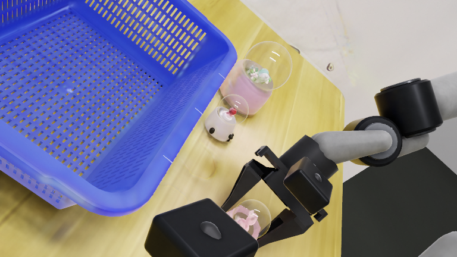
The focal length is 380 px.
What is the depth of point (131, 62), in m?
0.52
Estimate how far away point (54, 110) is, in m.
0.40
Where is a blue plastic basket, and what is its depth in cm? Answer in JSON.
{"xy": [181, 98], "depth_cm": 43.3}
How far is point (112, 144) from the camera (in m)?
0.42
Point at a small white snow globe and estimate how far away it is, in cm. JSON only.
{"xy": [218, 121], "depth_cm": 53.5}
